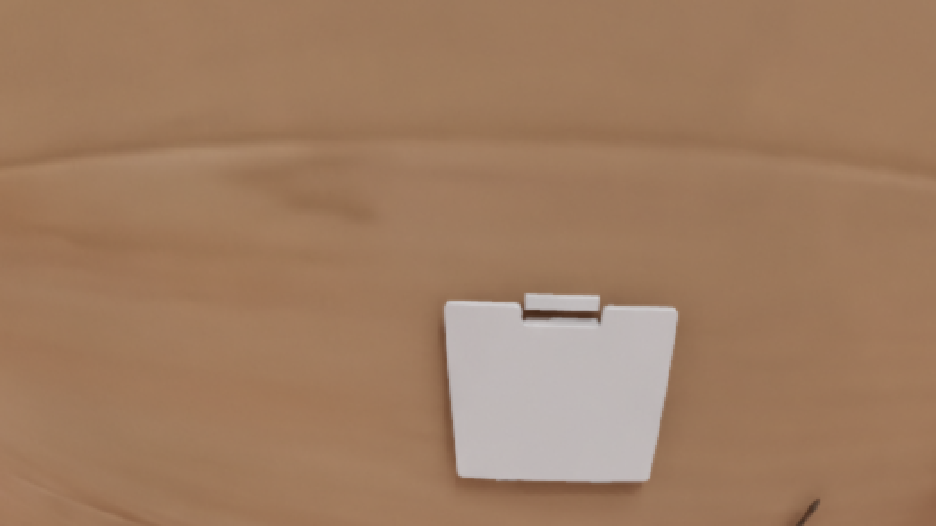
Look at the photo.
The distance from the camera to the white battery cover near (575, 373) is 142 millimeters.
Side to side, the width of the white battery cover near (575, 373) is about 59 millimeters.
